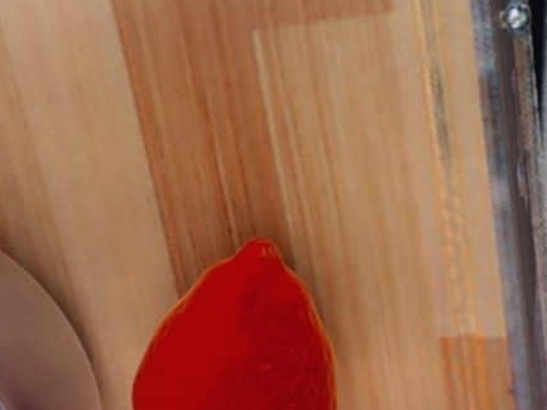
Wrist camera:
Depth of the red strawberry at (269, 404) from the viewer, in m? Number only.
0.171

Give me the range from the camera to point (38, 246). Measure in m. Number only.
0.221

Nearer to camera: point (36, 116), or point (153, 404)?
point (153, 404)

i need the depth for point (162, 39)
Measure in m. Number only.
0.190

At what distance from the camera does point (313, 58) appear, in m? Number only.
0.180

